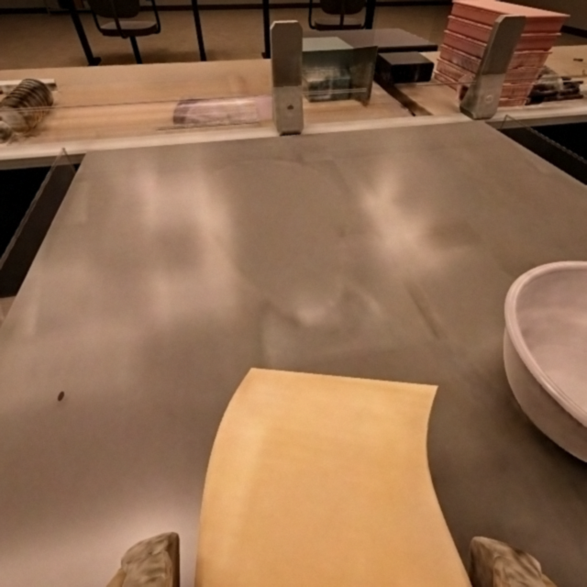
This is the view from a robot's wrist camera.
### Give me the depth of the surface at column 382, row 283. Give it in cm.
28.4 cm

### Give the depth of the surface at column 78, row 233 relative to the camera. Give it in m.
0.330 m

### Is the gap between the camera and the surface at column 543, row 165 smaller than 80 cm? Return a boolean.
true

